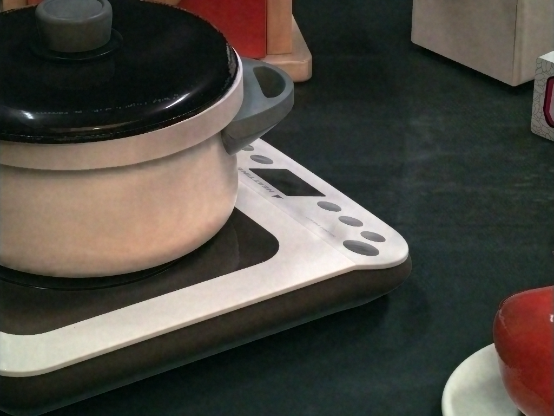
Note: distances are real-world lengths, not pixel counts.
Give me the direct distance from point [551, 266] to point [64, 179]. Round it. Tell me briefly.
Close to 21 cm.
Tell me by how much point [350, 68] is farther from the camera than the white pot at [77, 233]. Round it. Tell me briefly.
Close to 26 cm.
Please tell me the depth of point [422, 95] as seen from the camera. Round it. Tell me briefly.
About 88 cm from the camera.
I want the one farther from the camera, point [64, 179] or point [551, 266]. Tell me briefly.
Point [551, 266], by depth.
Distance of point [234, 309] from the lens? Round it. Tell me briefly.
Roughly 65 cm from the viewpoint.
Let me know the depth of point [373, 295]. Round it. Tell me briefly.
69 cm, roughly.
